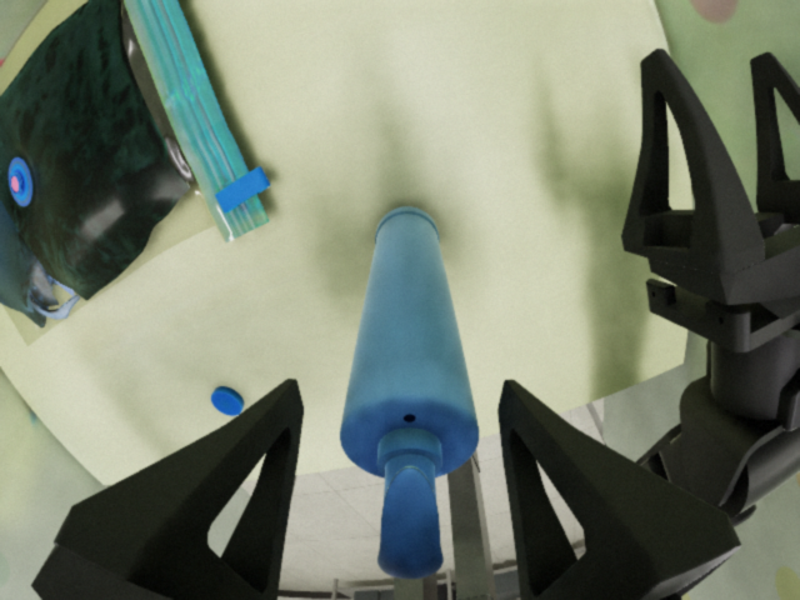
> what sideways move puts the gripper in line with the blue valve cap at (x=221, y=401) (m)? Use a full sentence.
Lining my fingers up with the blue valve cap at (x=221, y=401) takes a sideways move of 0.187 meters to the left.
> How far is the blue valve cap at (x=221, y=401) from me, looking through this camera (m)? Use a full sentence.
The distance from the camera to the blue valve cap at (x=221, y=401) comes out to 0.340 meters.
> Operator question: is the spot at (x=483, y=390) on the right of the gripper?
yes
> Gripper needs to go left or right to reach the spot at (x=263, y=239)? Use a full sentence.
With the gripper as reference, the spot at (x=263, y=239) sits to the left.
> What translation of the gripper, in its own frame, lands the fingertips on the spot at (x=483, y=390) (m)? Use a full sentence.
In the end effector's own frame, reaching the spot at (x=483, y=390) takes a move of 0.076 meters to the right, 0.161 meters down and 0.170 meters forward.
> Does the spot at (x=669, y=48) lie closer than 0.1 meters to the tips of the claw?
no
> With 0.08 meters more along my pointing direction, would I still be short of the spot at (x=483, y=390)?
yes
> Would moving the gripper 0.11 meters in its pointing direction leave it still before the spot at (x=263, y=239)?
yes
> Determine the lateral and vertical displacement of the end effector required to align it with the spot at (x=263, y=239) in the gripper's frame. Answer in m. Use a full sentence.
The sideways and vertical offset from the gripper's axis to the spot at (x=263, y=239) is 0.107 meters to the left and 0.011 meters down.
